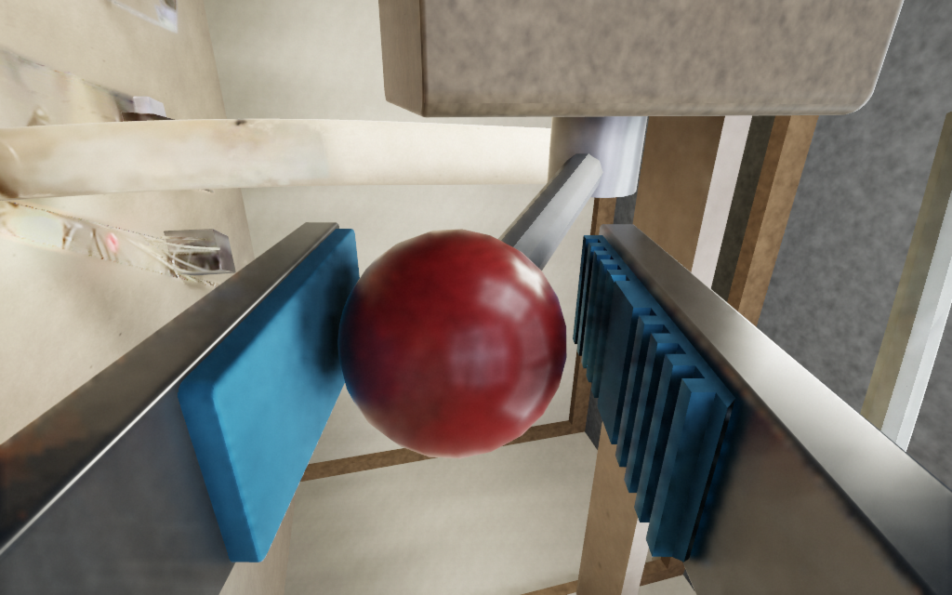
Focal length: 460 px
Calculate the end-effector-frame translation, excluding approach, that aligns the gripper with the spot at pixel x=612, y=194. Measure in cm. Return JSON. Use signs: + is right and up.
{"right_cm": 3.5, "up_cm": 0.8}
Say whether the spot at pixel x=561, y=145 is left of the gripper. Return JSON.
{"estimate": false}
from the fingertips, is the spot at pixel x=648, y=23 under 3cm away
Return JSON.
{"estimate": false}
How much distance separates the camera from the spot at pixel x=561, y=145 in cm? Return JSON.
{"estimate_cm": 11.7}
What's the remaining forward stroke to the spot at pixel x=612, y=194 in cm? Return JSON.
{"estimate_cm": 4.0}
